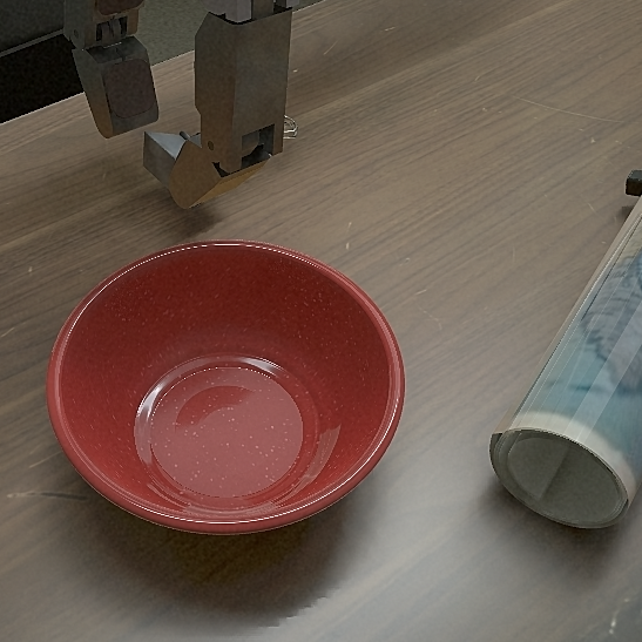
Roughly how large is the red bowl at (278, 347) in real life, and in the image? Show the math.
Actual size ≈ 15.9 cm
Edge pixels: (45, 387), (404, 387)
Apparent size = 404 - 45 = 359 px
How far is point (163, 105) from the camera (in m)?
0.609
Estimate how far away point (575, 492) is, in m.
0.403
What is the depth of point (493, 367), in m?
0.460
